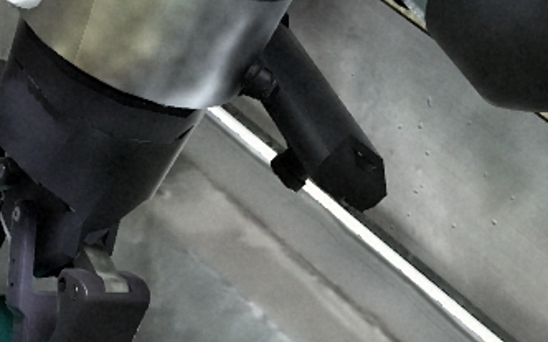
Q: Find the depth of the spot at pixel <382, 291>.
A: 614 millimeters
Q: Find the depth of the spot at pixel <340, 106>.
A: 414 millimeters
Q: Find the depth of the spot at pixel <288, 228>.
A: 631 millimeters
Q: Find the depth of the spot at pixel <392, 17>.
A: 592 millimeters
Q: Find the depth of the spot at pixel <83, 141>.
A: 362 millimeters
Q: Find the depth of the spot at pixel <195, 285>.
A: 571 millimeters
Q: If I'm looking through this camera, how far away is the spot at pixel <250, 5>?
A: 334 millimeters
